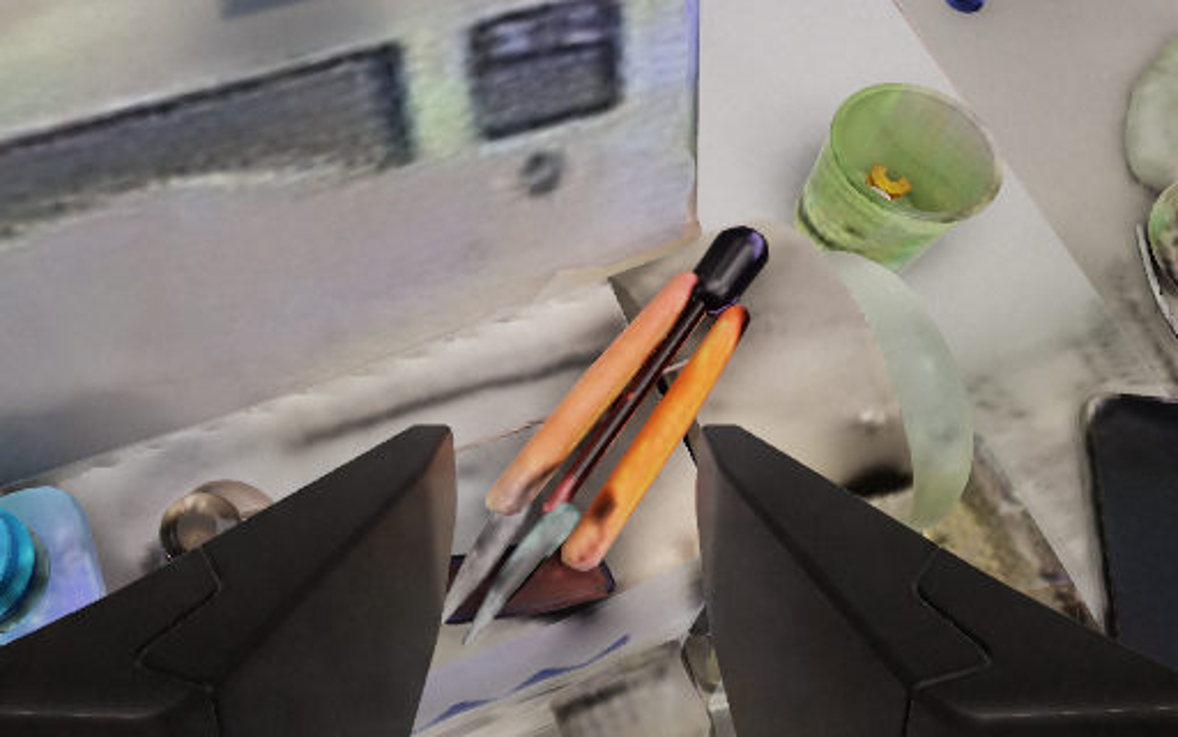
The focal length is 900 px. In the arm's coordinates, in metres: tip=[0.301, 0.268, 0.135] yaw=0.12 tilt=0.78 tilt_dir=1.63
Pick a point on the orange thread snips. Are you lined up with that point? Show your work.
Orange thread snips: pixel (739, 254)
Where the gripper would land, going straight down: (557, 587)
Error right in the image ≈ 0.039 m
Error up in the image ≈ 0.070 m
Image right, in the arm's axes = (cos(yaw), sin(yaw)) = (cos(0.12), sin(0.12)) = (0.993, 0.120)
Image up, in the arm's axes = (-sin(yaw), cos(yaw)) = (-0.120, 0.993)
Move = error right × image right + error up × image up = 0.039 × (0.993, 0.120) + 0.070 × (-0.120, 0.993) = (0.030, 0.074) m
Target = tip + move = (0.301, 0.268) + (0.030, 0.074) = (0.331, 0.342) m
Distance to move = √(0.030² + 0.074²) = 0.080 m
Lined up (within 0.02 m)? 0.080 ≥ 0.02, so no
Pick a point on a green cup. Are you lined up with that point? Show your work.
Green cup: pixel (937, 201)
Where the gripper would land, going straight down: (557, 587)
Error right in the image ≈ 0.191 m
Error up in the image ≈ 0.217 m
Image right, in the arm's axes = (cos(yaw), sin(yaw)) = (cos(0.12), sin(0.12)) = (0.993, 0.120)
Image up, in the arm's axes = (-sin(yaw), cos(yaw)) = (-0.120, 0.993)
Move = error right × image right + error up × image up = 0.191 × (0.993, 0.120) + 0.217 × (-0.120, 0.993) = (0.164, 0.238) m
Target = tip + move = (0.301, 0.268) + (0.164, 0.238) = (0.465, 0.506) m
Distance to move = √(0.164² + 0.238²) = 0.289 m
Lined up (within 0.02 m)? 0.289 ≥ 0.02, so no
